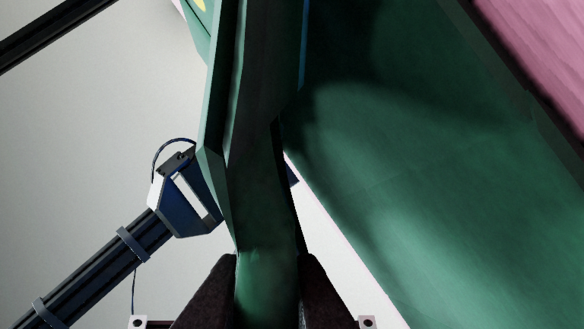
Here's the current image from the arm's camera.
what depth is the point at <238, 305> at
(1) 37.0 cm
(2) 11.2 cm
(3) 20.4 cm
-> (2) 11.2 cm
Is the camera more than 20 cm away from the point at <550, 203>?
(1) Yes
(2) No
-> (2) No
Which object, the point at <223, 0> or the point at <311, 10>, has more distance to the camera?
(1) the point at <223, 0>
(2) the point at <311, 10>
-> (2) the point at <311, 10>
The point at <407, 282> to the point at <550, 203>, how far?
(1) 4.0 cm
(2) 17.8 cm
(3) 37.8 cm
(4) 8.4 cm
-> (2) 17.8 cm
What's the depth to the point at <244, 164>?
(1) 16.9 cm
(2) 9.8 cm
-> (2) 9.8 cm
